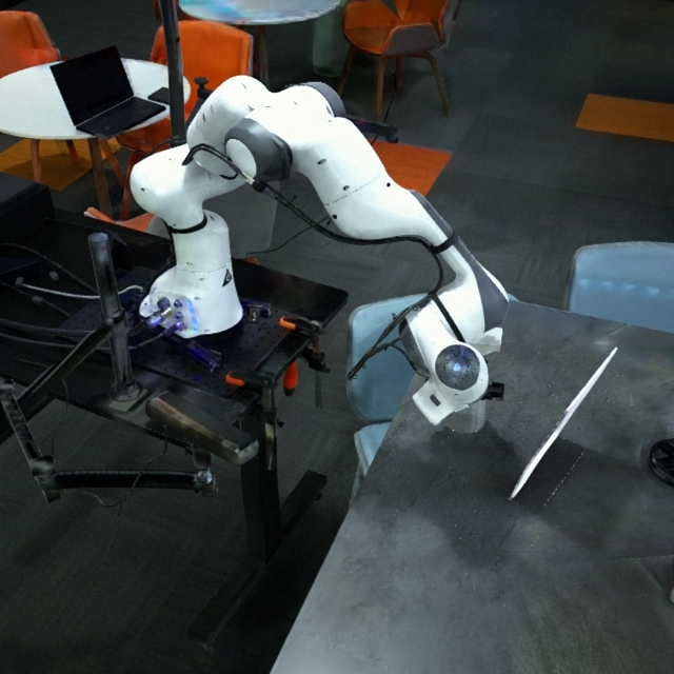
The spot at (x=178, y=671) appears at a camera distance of 2.31 m.
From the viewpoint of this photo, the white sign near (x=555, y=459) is 1.59 m away.
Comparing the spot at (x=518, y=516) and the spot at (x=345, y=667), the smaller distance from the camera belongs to the spot at (x=345, y=667).
